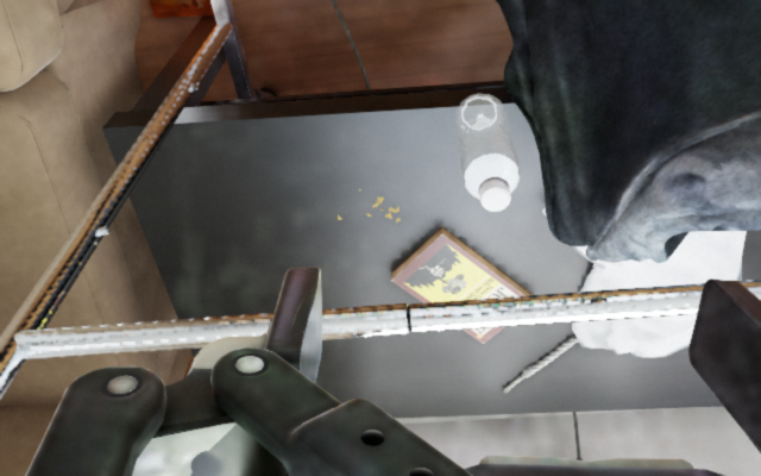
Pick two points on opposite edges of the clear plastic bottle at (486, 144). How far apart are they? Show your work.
Actual size ≈ 5.8 cm
Edge pixels: (459, 150), (512, 140)
Apparent size = √((512 − 459)² + (150 − 140)²) = 54 px
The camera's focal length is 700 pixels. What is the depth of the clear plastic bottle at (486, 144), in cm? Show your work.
Depth = focal length × actual size ÷ apparent size = 700 × 5.8 ÷ 54 = 75.2 cm
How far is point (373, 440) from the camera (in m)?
0.09
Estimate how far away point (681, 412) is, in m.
1.57
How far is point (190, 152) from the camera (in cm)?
90.5
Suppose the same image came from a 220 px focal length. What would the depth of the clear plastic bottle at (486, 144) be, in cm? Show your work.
Depth = focal length × actual size ÷ apparent size = 220 × 5.8 ÷ 54 = 23.6 cm
